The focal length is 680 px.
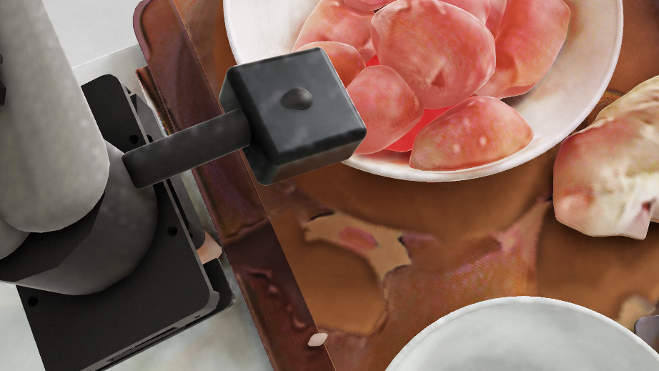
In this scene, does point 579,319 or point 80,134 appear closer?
point 80,134

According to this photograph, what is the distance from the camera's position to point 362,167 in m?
0.31

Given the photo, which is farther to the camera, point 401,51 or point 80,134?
point 401,51

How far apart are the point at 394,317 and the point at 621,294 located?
0.11m

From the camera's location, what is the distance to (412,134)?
329mm

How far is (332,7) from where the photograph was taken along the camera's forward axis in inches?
13.65

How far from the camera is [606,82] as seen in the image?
32.2cm

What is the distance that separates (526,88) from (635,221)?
0.273 ft

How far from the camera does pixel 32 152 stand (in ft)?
0.60

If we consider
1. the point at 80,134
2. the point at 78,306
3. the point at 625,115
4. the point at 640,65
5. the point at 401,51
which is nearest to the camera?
the point at 80,134

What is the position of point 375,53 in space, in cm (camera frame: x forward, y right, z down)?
(34.5, 2.4, -6.7)

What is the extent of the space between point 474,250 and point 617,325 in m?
0.09

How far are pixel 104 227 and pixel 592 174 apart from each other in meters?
0.23

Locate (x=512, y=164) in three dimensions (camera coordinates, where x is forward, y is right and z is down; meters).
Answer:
(0.308, 0.084, -0.010)

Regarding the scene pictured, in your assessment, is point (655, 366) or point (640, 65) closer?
point (655, 366)

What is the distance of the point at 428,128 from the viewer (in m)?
0.32

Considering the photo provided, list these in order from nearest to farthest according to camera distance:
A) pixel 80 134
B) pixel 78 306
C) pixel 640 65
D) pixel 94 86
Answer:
1. pixel 80 134
2. pixel 78 306
3. pixel 94 86
4. pixel 640 65

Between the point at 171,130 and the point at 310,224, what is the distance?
0.298ft

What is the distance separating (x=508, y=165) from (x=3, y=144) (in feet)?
0.69

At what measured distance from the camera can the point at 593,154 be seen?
330mm

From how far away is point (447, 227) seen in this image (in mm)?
340

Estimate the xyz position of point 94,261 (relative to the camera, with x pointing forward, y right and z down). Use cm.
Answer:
(22.0, -7.6, 2.4)

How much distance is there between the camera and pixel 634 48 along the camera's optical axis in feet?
1.22
